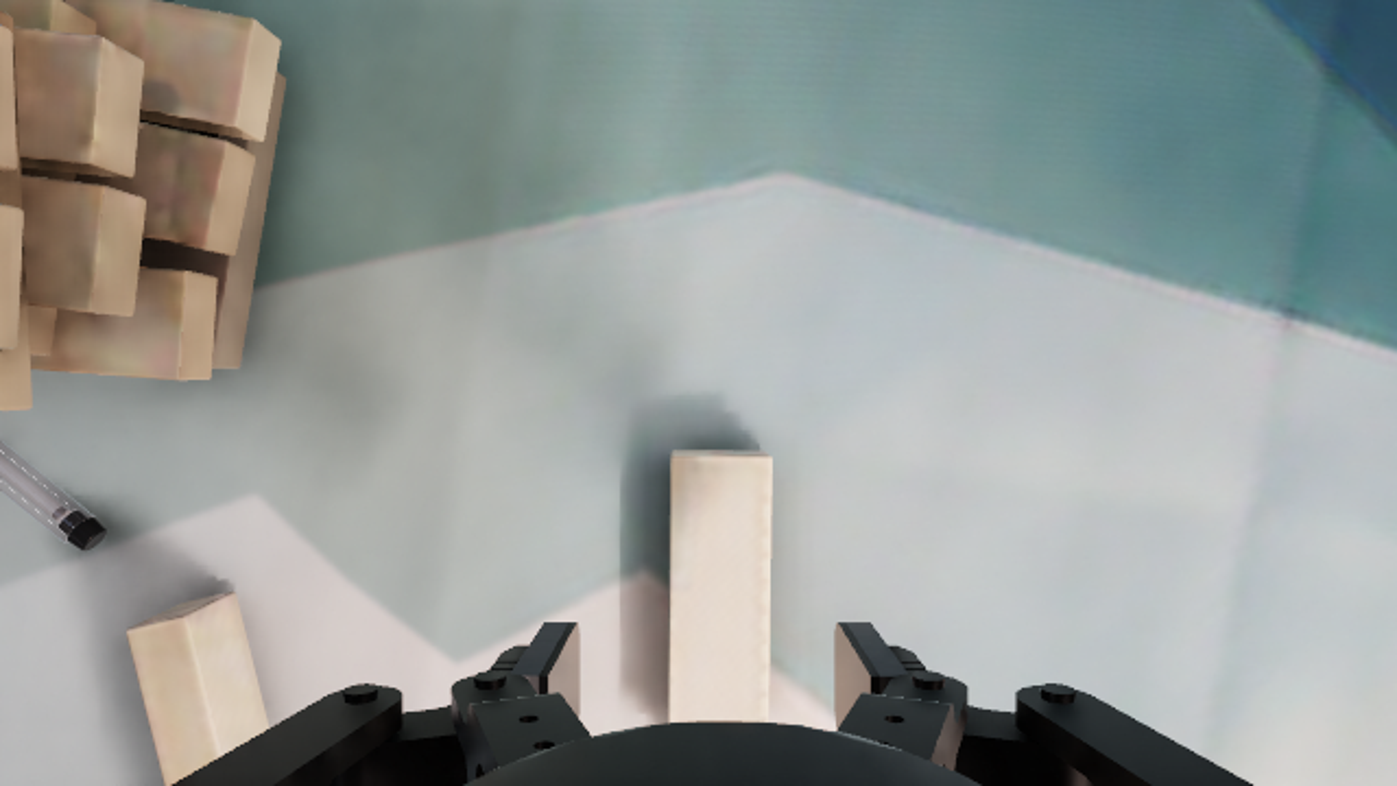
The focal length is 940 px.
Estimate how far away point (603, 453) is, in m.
0.243
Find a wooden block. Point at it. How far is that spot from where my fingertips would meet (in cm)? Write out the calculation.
Where the fingertips would meet: at (706, 676), depth ≈ 18.9 cm
Wooden block: at (701, 531), depth ≈ 22.8 cm
Ahead = object depth - fingertip depth = 22.8 - 18.9 = 3.9 cm
Right of the fingertips ≈ -0.1 cm
Down from the fingertips ≈ -2.3 cm
Distance = √(ahead² + right² + down²) = √(3.9² + (-0.1)² + (-2.3)²) = 4.5 cm
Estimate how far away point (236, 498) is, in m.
0.242
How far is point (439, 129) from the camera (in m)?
0.241
